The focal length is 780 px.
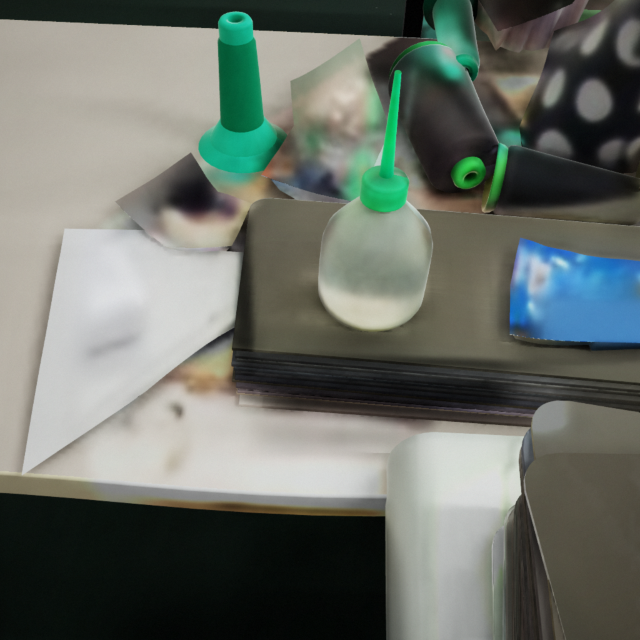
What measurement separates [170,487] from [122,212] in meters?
0.24

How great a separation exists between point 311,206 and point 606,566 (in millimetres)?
353

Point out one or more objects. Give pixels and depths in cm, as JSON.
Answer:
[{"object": "clear bottle", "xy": [390, 279], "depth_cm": 43.8}, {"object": "white sheet", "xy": [123, 334], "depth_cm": 48.7}, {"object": "blue packet", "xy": [602, 300], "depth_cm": 47.7}, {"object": "black cone", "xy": [432, 104], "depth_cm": 59.0}, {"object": "green cone core", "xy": [235, 139], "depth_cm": 61.6}]

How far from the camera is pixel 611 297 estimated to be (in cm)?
47.9

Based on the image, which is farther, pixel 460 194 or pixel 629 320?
pixel 460 194

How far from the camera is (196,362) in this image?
0.49 m

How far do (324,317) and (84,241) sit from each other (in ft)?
0.62

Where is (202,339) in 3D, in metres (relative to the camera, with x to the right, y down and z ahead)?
(-0.073, 0.012, 0.488)

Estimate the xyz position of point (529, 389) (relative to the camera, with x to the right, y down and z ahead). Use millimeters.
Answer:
(122, 40, 453)

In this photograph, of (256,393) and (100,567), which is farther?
(100,567)

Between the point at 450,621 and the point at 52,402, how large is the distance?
0.835 feet

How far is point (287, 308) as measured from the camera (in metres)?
0.48

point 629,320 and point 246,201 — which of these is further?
point 246,201

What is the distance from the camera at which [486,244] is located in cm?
52.5

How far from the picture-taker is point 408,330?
0.47 metres

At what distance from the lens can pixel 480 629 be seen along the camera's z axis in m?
0.34

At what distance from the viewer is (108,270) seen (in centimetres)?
52.5

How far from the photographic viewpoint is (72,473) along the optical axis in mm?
431
